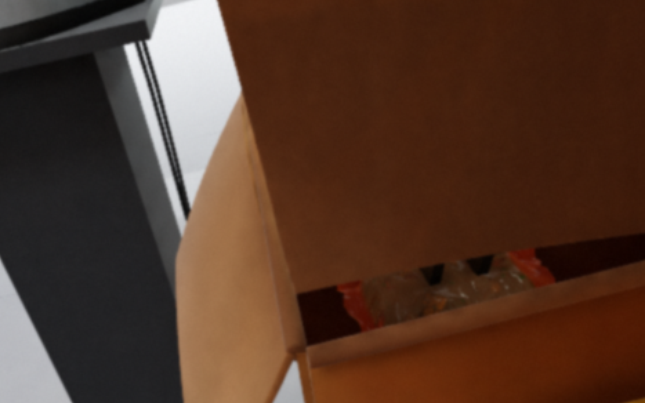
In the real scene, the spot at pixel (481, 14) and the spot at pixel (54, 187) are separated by forty centimetres, point to point.
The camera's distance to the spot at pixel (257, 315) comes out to twenty-three centimetres.
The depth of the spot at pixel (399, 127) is sixteen centimetres.
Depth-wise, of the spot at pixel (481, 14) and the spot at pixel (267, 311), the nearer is the spot at pixel (481, 14).
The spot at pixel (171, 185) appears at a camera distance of one hundred eighty-one centimetres.
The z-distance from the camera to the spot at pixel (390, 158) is sixteen centimetres.
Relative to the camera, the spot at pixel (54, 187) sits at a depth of forty-six centimetres.
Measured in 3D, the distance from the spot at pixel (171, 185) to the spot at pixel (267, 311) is one hundred sixty-five centimetres.
